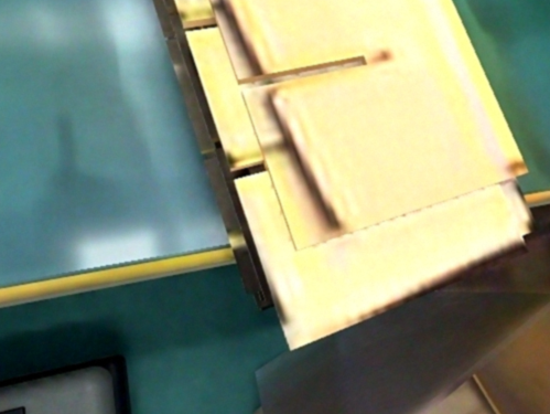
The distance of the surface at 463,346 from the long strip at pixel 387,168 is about 16.8 inches.
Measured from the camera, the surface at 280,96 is 4.6 inches away.
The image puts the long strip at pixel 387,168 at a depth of 4.5 inches.
